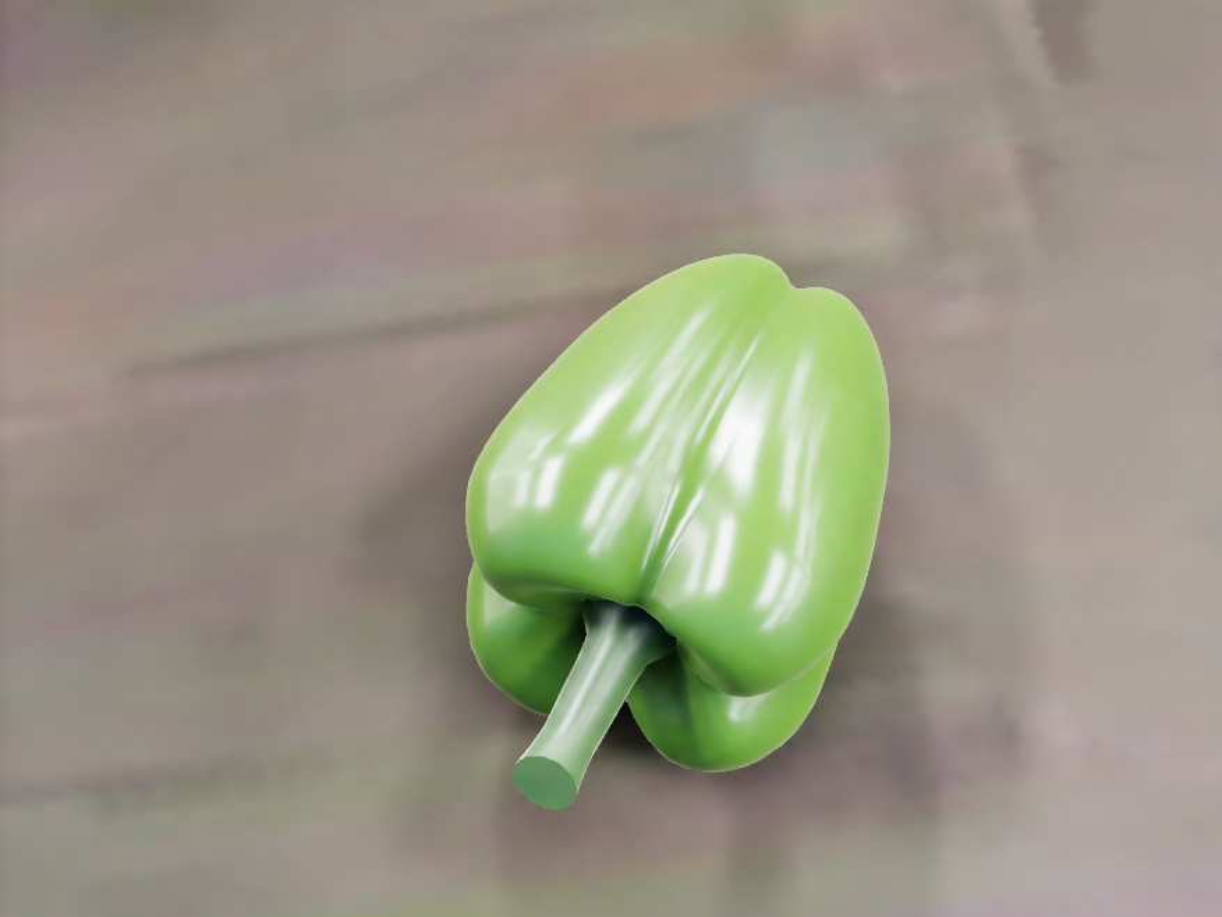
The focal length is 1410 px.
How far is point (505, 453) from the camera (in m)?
0.139
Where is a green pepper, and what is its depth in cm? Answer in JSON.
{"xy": [737, 485], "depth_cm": 13.8}
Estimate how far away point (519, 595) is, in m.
0.143
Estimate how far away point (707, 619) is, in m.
0.134
